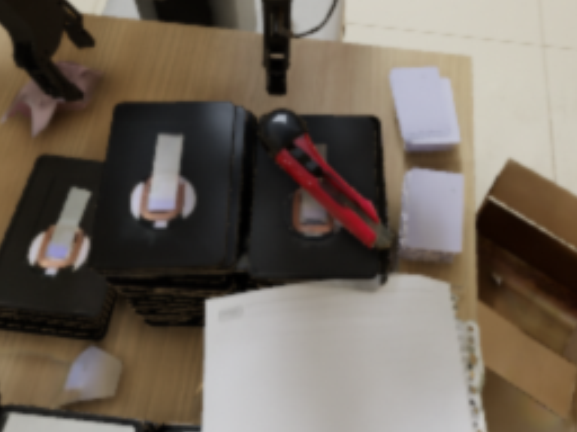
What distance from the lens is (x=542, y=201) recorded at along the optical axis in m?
1.291

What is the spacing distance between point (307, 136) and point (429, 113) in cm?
19.2

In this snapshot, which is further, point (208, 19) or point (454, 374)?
point (208, 19)

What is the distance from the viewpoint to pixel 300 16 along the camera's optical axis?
1342mm

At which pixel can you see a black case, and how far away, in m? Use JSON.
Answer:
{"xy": [174, 237], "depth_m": 0.518}

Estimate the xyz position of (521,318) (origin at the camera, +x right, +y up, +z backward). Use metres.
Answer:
(0.506, -0.223, -1.365)

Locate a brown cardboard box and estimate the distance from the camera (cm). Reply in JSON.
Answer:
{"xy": [542, 329], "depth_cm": 135.3}

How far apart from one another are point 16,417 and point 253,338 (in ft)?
0.549

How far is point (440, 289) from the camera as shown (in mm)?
513

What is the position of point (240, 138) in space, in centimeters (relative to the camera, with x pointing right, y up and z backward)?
(-3.9, 6.7, -55.9)

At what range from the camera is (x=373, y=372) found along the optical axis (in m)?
0.495

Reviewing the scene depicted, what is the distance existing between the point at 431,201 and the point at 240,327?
0.236 metres

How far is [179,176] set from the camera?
541 mm

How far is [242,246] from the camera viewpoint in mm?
532

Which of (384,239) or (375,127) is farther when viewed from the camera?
(375,127)

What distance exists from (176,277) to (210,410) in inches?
4.55

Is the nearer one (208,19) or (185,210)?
(185,210)

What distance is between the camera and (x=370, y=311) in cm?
50.8

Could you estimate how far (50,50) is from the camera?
634 mm
